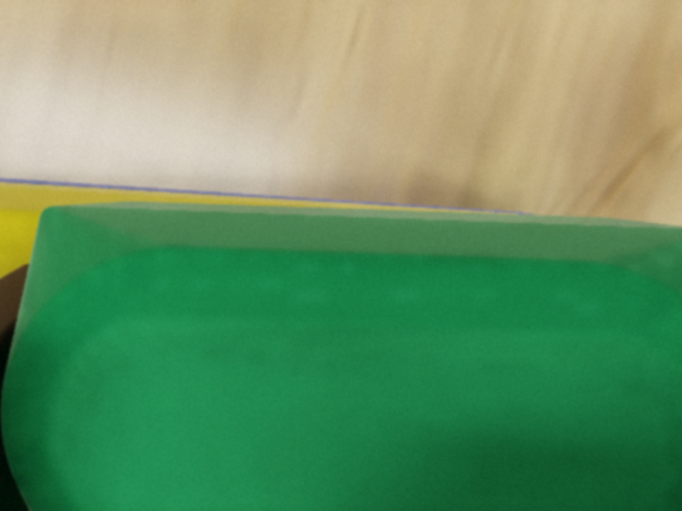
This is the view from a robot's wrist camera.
deeper of pixel (665, 12) and pixel (212, 246) - Pixel (665, 12).
distance camera to pixel (651, 508) - 74 millimetres.
range to pixel (225, 420) - 74 millimetres.
pixel (31, 136) depth from viewpoint - 208 millimetres.
